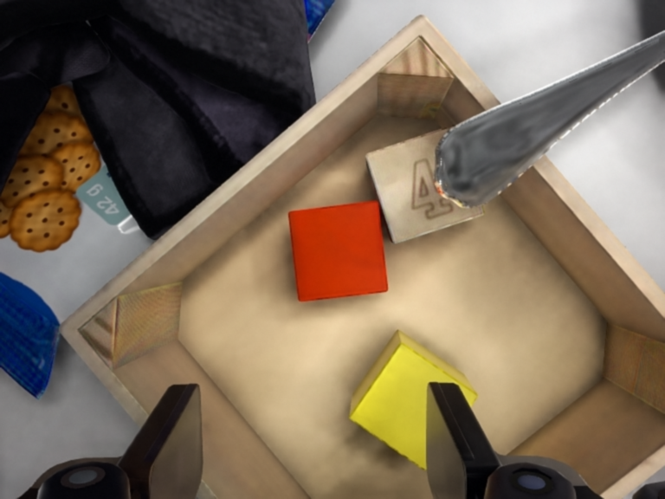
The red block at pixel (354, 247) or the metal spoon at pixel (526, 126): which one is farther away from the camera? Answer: the red block
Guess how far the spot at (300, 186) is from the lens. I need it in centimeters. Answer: 22.5 centimeters
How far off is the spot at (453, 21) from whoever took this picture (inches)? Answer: 8.8 inches
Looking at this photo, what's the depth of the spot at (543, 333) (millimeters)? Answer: 220 millimeters
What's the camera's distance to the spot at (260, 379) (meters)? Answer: 0.228 meters
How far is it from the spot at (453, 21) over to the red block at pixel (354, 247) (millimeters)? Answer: 93 millimeters
